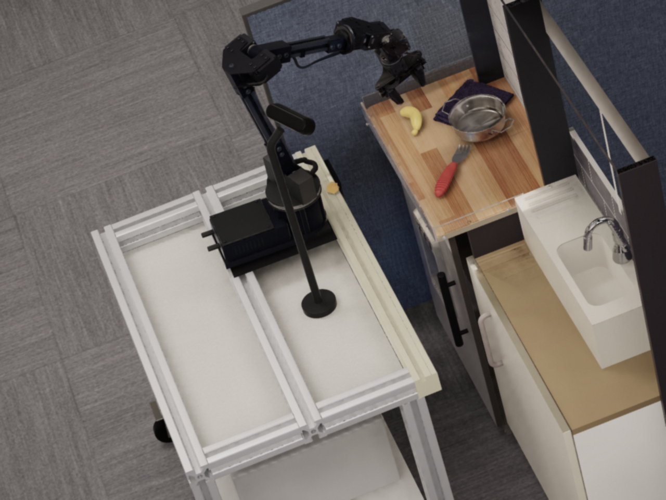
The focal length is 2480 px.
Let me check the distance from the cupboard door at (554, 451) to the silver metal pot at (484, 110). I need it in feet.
The direct distance between the cupboard door at (554, 451) and the silver metal pot at (484, 110) works out to 2.2 ft.
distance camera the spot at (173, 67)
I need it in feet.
The spot at (173, 67) is at a depth of 18.6 ft.
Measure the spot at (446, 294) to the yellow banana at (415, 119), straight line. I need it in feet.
The real-world distance between the spot at (446, 294) and the yellow banana at (415, 119) is approximately 1.1 ft.
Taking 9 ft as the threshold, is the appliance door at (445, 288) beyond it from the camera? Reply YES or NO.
YES
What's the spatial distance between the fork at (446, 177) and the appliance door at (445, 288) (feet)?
The vector from the fork at (446, 177) to the appliance door at (445, 288) has a length of 0.7 ft.
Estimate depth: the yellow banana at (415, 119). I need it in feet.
The picture puts the yellow banana at (415, 119) at a depth of 14.6 ft.
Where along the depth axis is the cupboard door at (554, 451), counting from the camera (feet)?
Looking through the camera, the cupboard door at (554, 451) is about 13.5 ft away.
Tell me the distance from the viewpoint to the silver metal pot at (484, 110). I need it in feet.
The silver metal pot at (484, 110) sits 14.5 ft from the camera.
